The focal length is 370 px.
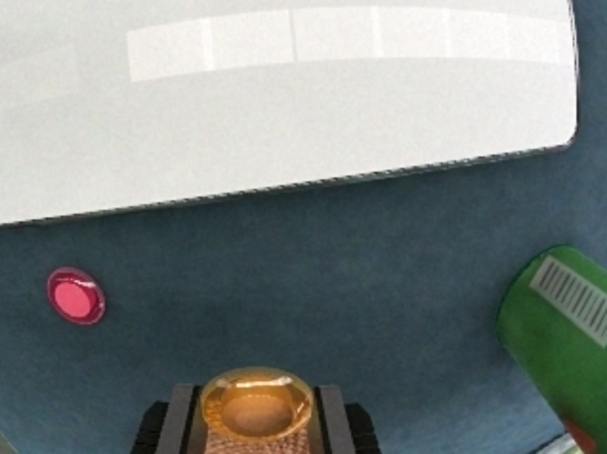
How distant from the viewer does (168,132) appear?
11.7 centimetres

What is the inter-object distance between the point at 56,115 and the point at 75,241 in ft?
0.185

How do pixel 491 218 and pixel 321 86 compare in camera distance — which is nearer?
pixel 321 86

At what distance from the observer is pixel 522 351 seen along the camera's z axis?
0.499 feet

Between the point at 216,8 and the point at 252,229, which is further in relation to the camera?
the point at 252,229

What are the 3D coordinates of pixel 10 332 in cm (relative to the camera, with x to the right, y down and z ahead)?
(-16.1, 6.6, 15.3)

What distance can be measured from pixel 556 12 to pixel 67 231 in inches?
9.25

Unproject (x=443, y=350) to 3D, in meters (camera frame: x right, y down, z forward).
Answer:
(0.076, 0.067, 0.181)

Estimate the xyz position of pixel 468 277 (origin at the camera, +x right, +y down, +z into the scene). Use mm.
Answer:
(80, 26, 165)

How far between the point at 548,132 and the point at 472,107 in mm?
44

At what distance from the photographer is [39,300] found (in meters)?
0.147

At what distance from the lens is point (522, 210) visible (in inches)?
6.11

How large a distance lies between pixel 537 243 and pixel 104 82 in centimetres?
20.8

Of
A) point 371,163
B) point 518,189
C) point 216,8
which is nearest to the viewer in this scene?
point 216,8

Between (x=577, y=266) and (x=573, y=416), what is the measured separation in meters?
0.071

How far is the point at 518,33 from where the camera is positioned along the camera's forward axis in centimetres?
11.6

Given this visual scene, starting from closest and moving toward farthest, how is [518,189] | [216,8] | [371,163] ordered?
[216,8], [371,163], [518,189]

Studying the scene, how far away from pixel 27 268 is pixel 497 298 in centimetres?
23.5

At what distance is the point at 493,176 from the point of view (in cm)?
14.7

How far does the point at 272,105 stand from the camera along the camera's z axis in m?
0.118

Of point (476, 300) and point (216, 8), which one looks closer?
point (216, 8)

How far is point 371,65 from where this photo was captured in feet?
0.381

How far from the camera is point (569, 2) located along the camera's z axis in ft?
0.366
